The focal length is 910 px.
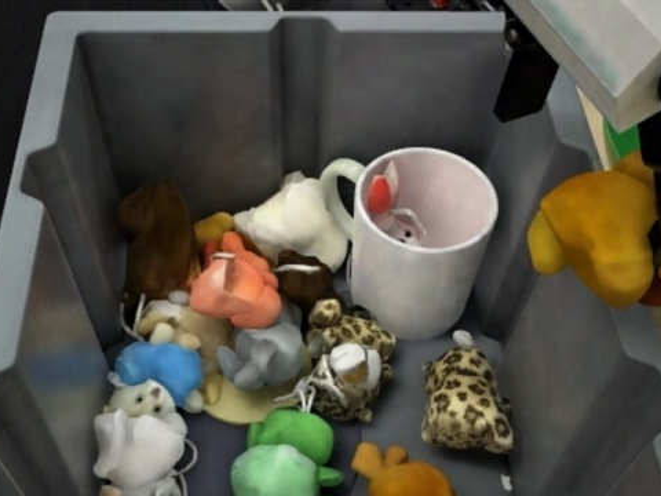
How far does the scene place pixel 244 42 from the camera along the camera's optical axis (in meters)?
0.476

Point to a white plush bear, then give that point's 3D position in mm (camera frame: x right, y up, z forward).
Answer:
[138,452], at (-93, -100, 439)

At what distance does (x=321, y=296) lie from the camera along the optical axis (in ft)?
1.697

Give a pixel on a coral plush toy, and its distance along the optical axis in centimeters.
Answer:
[223, 283], 49.0 centimeters

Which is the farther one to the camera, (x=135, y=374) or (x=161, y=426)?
(x=135, y=374)

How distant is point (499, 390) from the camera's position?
51.4 cm

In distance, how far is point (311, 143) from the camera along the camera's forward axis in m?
0.546

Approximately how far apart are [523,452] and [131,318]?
24.0 cm

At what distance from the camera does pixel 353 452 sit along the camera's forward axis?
1.616ft

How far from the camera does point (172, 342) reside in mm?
498

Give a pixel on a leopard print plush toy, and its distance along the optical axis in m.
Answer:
(353, 386), 0.490 m

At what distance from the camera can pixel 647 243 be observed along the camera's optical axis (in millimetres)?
319

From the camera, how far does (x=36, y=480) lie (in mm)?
393

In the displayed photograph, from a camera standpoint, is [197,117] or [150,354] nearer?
[150,354]

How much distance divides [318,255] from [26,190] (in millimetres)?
197

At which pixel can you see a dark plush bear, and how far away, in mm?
(300,272), 511 mm

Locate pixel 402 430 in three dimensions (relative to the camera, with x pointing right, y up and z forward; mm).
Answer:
(40, -102, 505)

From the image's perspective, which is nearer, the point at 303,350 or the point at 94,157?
the point at 94,157

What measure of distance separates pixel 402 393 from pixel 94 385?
173mm

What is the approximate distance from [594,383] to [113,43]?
291mm

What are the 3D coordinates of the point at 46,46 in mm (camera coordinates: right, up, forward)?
(-144, 102, 455)
